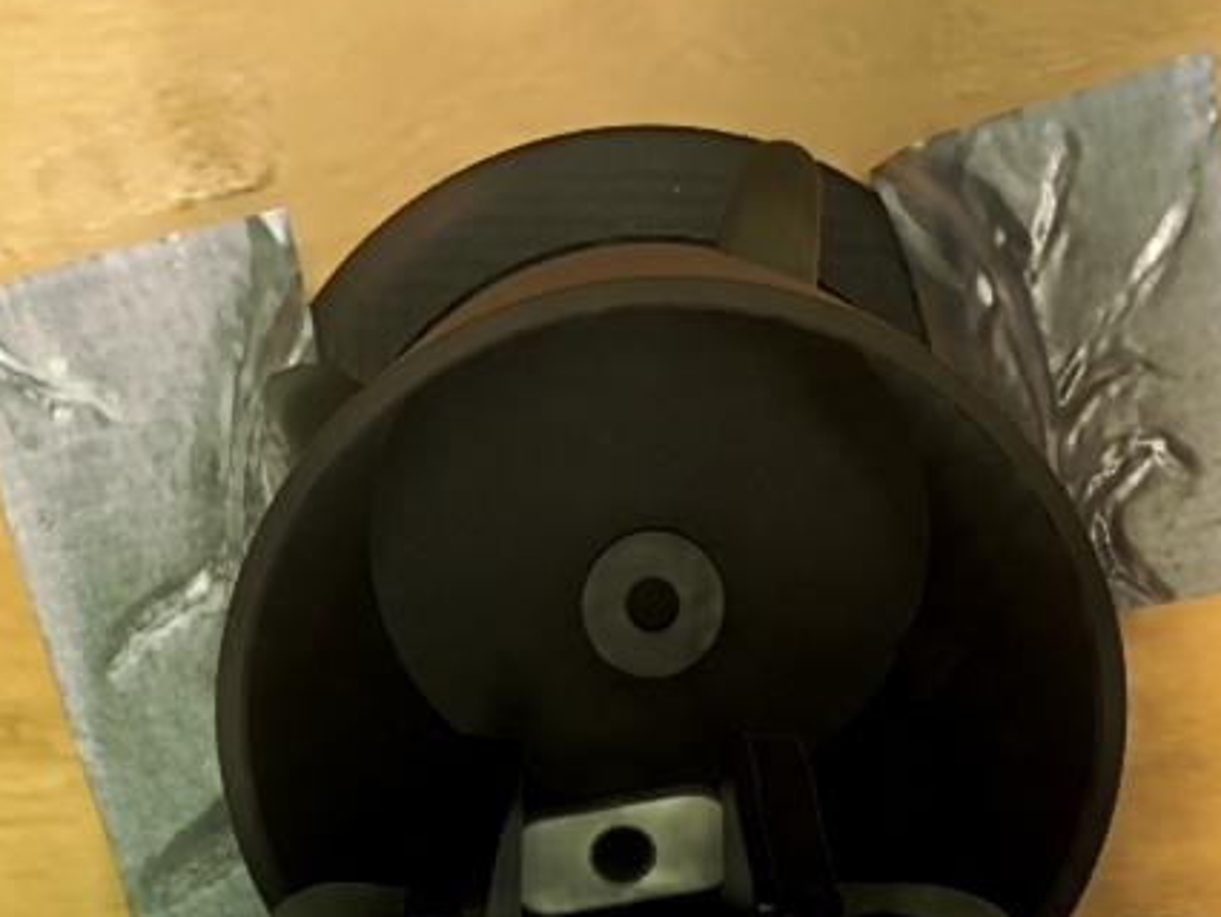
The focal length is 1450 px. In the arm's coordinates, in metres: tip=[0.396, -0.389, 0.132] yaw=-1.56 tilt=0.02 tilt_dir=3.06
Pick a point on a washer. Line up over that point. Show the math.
Washer: pixel (609, 591)
Spot straight below the gripper: (615, 656)
Gap right in the image ≈ -0.001 m
Gap up in the image ≈ 0.009 m
Image right, in the arm's axes = (cos(yaw), sin(yaw)) = (cos(-1.56), sin(-1.56)) = (0.011, -1.000)
Image up, in the arm's axes = (-sin(yaw), cos(yaw)) = (1.000, 0.011)
Move = gap right × image right + gap up × image up = -0.001 × (0.011, -1.000) + 0.009 × (1.000, 0.011) = (0.009, 0.001) m
Target = tip + move = (0.396, -0.389) + (0.009, 0.001) = (0.405, -0.388) m
Distance to move = √(0.009² + 0.001²) = 0.009 m
Lined up before moving (within 0.02 m)? 0.009 < 0.02, so yes
